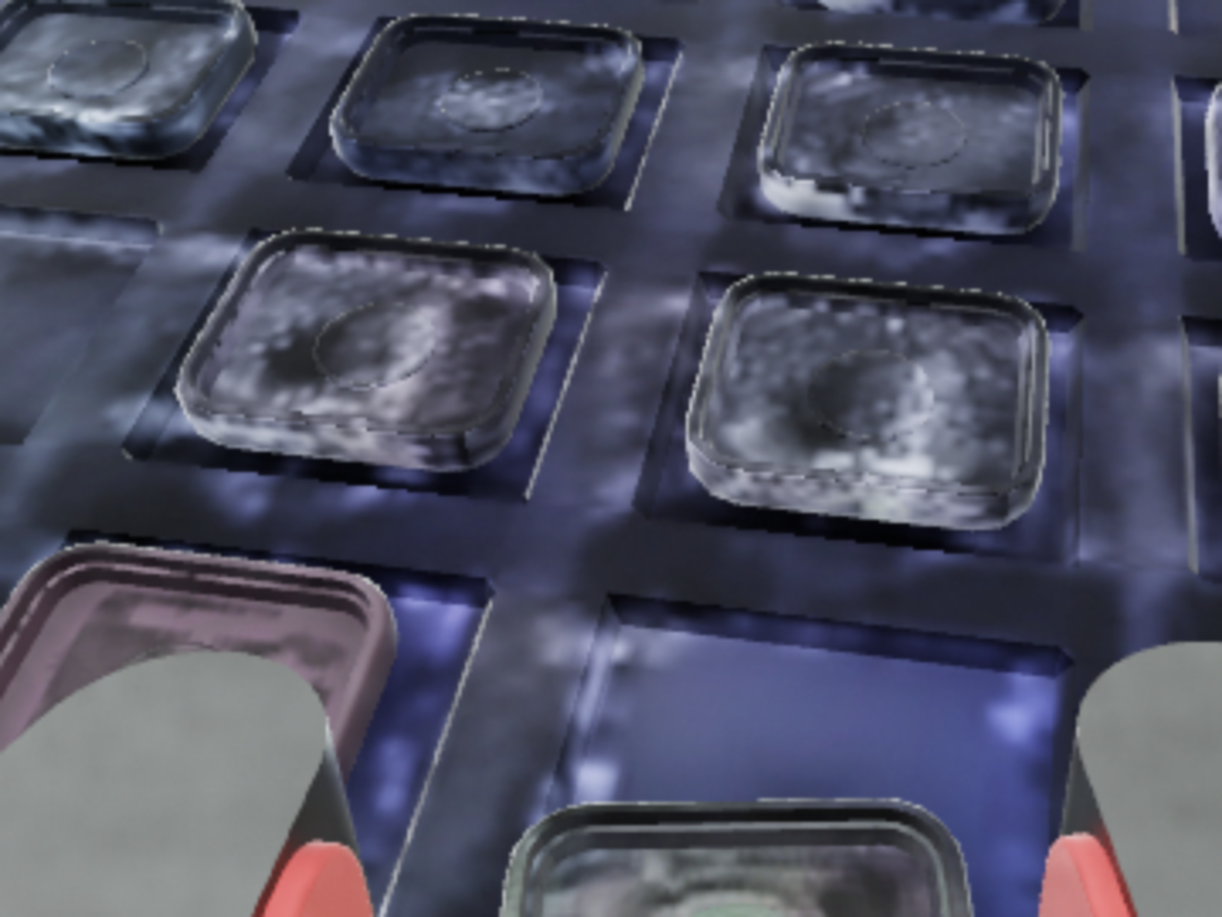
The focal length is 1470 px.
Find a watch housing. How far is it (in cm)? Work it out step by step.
Location: (911, 130)
Edges: (767, 123), (1058, 149)
Size in the image = √((1058 - 767)² + (149 - 123)²) = 292 px
Real size ≈ 4.7 cm
Depth = focal length · real size / size in the image = 1470 · 4.7 / 292 = 23.7 cm
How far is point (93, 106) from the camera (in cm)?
25.6
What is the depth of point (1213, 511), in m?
0.199
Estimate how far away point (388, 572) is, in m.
0.191
